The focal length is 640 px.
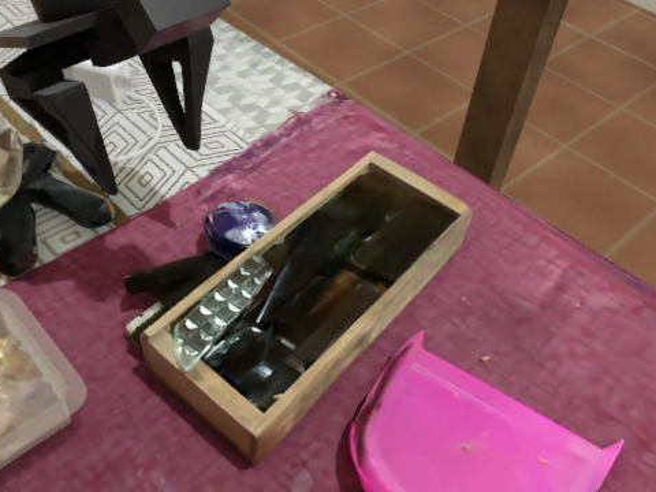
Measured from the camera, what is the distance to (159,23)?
0.278 meters

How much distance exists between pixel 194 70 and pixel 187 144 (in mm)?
58

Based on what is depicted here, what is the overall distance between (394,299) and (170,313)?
141 millimetres

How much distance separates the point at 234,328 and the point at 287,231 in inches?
3.44

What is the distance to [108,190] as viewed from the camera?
0.381 m

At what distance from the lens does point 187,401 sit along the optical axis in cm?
37.6

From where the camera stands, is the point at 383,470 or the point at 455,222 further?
the point at 455,222

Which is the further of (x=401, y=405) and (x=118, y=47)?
(x=401, y=405)

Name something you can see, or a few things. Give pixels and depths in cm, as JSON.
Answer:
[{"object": "clear plastic container", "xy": [10, 451], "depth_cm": 32.5}, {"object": "black glove", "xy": [18, 219], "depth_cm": 46.0}, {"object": "dark glass offcut", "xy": [372, 190], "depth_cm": 47.5}]

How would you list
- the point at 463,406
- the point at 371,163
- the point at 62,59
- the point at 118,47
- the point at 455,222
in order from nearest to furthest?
the point at 118,47, the point at 62,59, the point at 463,406, the point at 455,222, the point at 371,163

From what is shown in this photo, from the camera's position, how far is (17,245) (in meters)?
0.442

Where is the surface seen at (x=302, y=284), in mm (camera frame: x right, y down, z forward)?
(-16, 25, 405)

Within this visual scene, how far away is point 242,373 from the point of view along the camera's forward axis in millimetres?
363

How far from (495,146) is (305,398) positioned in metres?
0.526

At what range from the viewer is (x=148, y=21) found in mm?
278

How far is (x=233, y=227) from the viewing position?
461mm

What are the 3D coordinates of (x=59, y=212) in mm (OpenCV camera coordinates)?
(-203, -25, 479)

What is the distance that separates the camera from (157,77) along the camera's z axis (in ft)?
1.353
